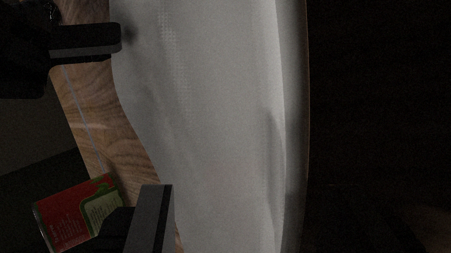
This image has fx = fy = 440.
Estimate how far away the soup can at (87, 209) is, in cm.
48.3
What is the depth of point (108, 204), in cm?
51.7
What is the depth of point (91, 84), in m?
0.464
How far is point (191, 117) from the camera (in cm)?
19.2
